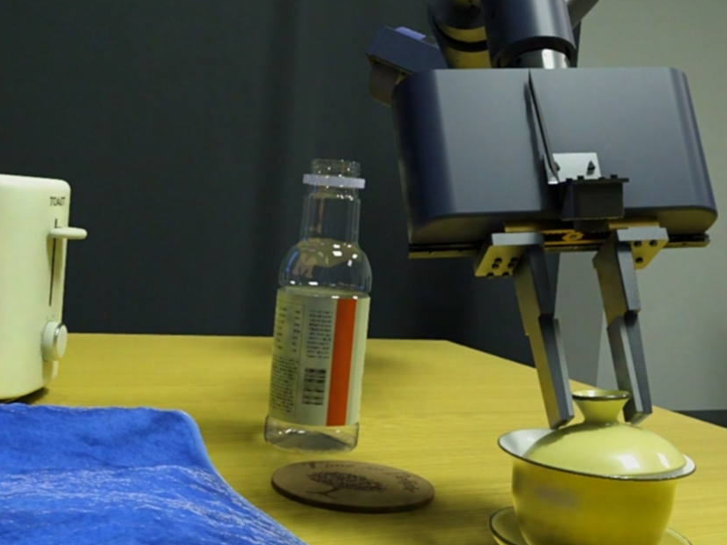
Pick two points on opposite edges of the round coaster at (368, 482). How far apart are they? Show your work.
Actual span ≈ 9.3 cm
Edges: (271, 479), (434, 494)
Span in pixels = √((434 - 271)² + (494 - 479)²) = 164 px
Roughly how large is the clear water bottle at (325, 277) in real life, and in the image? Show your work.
Actual span ≈ 19.2 cm
Edges: (309, 455), (336, 160)
Span in pixels = √((336 - 309)² + (455 - 160)²) = 296 px
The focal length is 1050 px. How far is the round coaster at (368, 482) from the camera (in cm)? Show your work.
Distance from the camera = focal length · actual span / span in pixels = 1050 · 9.3 / 164 = 59.5 cm
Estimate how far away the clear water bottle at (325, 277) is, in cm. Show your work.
Distance from the camera = focal length · actual span / span in pixels = 1050 · 19.2 / 296 = 68.1 cm
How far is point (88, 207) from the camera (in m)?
1.382
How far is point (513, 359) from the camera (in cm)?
170.0
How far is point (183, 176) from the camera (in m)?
1.439
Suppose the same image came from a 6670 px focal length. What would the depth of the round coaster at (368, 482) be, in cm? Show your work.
Distance from the camera = focal length · actual span / span in pixels = 6670 · 9.3 / 164 = 378.2 cm
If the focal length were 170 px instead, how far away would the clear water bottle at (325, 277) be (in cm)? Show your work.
Distance from the camera = focal length · actual span / span in pixels = 170 · 19.2 / 296 = 11.0 cm
